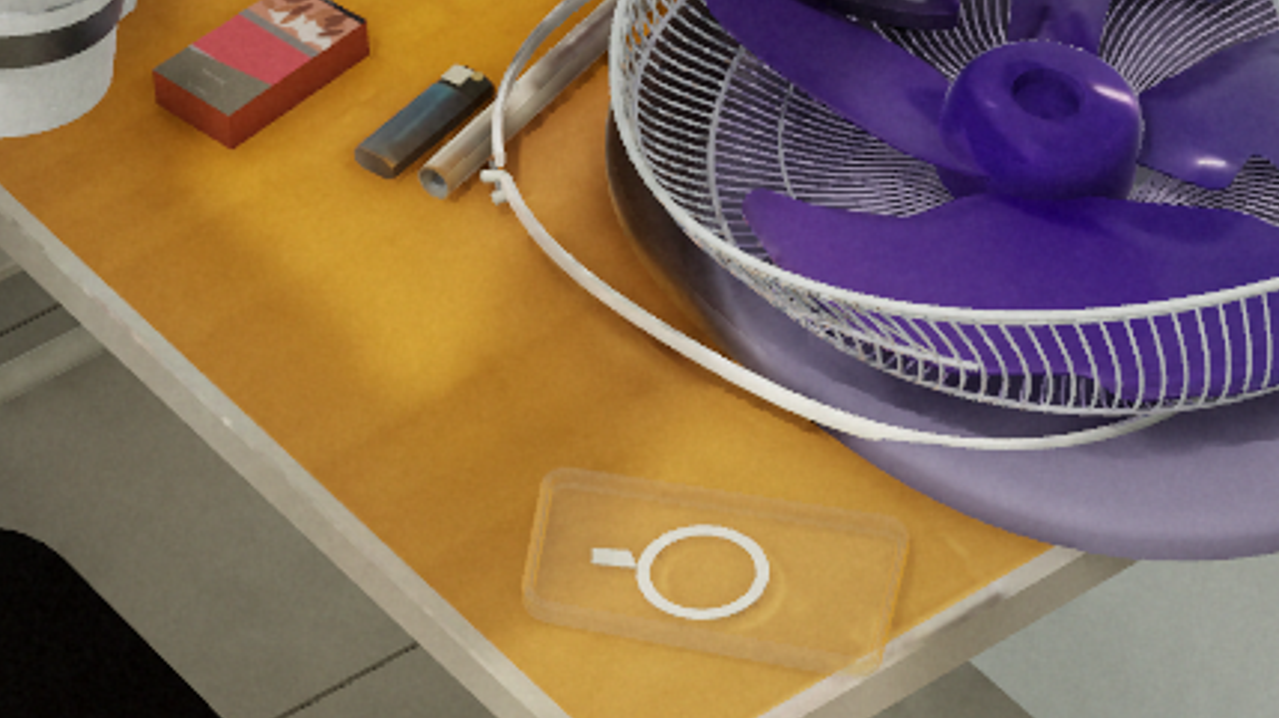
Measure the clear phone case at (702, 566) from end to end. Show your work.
Physical span ≈ 16.5 cm
Endpoints: (530, 535), (896, 601)
Span in the image = sqrt((896 - 530)^2 + (601 - 535)^2) = 372 px
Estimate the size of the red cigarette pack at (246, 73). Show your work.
Physical span ≈ 9.8 cm
Endpoints: (179, 118), (343, 9)
Span in the image = sqrt((343 - 179)^2 + (118 - 9)^2) = 197 px
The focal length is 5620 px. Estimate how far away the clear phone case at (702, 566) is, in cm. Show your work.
Distance from the camera = focal length * physical span / span in the image = 5620 * 16.5 / 372 = 249.3 cm
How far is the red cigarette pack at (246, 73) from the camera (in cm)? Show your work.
Distance from the camera = focal length * physical span / span in the image = 5620 * 9.8 / 197 = 279.6 cm
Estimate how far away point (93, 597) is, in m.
3.118
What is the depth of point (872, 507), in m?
2.491
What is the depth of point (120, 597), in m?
3.482
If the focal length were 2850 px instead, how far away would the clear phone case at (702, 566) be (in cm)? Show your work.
Distance from the camera = focal length * physical span / span in the image = 2850 * 16.5 / 372 = 126.4 cm
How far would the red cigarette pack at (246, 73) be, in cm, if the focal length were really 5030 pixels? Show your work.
Distance from the camera = focal length * physical span / span in the image = 5030 * 9.8 / 197 = 250.2 cm
